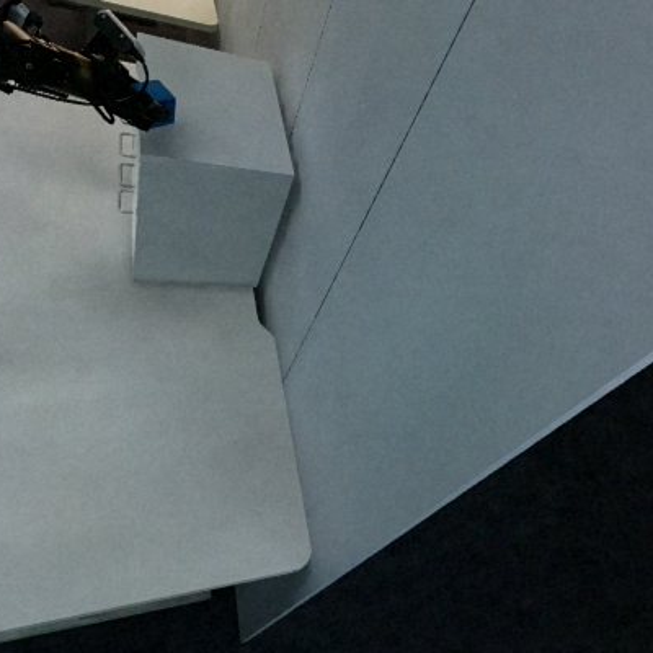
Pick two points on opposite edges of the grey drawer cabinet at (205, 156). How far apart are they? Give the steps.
Actual size ≈ 48.2 cm
Endpoints: (200, 283), (211, 49)
Size in the image = sqrt((211 - 200)^2 + (283 - 49)^2) = 234 px
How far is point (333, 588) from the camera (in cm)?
169.7
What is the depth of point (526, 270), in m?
0.491
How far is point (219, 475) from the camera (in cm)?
101.0
